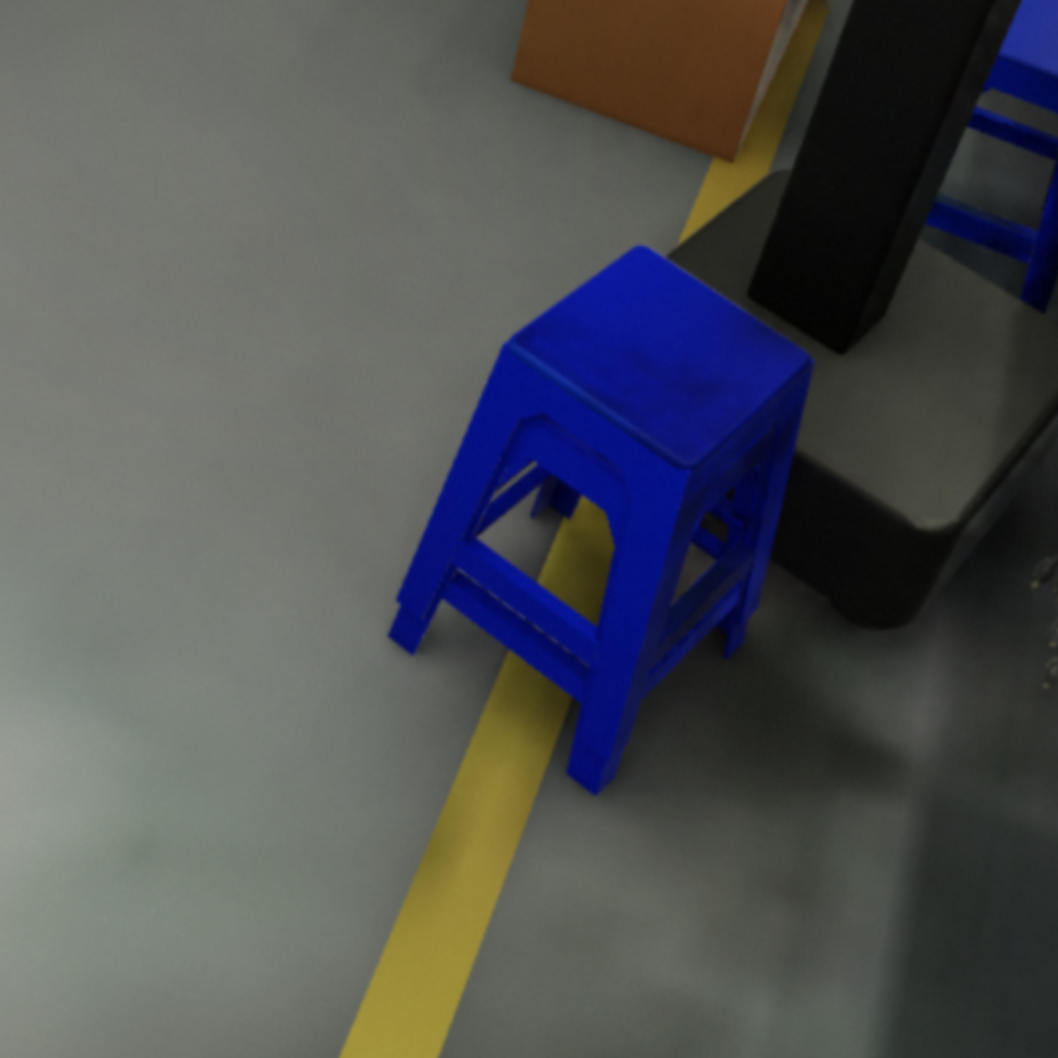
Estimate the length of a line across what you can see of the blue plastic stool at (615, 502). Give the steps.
Physical size ≈ 54.7 cm
Endpoints: (516, 654), (743, 309)
Size in pixels = √((743 − 516)² + (654 − 309)²) = 413 px
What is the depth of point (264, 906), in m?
2.313
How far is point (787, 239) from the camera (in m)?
2.761
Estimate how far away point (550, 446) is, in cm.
230.9
